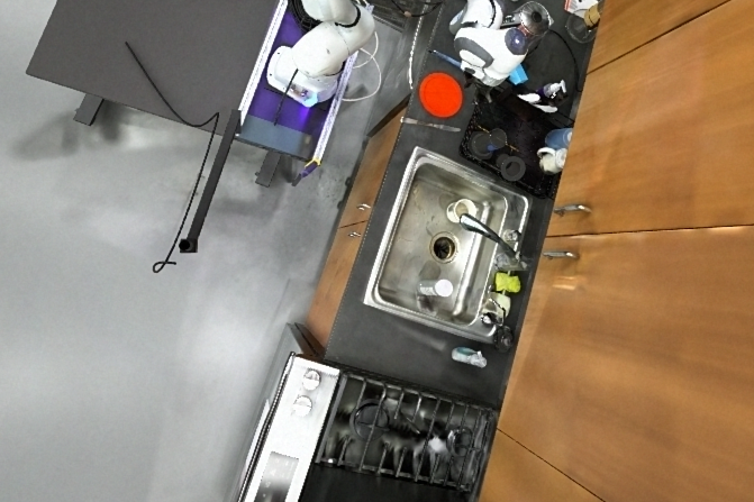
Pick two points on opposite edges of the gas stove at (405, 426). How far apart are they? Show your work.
Physical size ≈ 24.5 cm
Opposite edges: (394, 474), (415, 389)
Size in the image = √((415 - 394)² + (474 - 389)²) = 88 px
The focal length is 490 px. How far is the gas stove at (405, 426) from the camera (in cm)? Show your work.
Distance from the camera = focal length × physical size / size in the image = 490 × 24.5 / 88 = 136.4 cm
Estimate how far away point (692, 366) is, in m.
0.714
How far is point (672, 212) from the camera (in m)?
0.855
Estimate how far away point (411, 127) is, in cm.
164.4
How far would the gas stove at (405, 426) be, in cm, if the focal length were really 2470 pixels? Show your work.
Distance from the camera = focal length × physical size / size in the image = 2470 × 24.5 / 88 = 687.7 cm
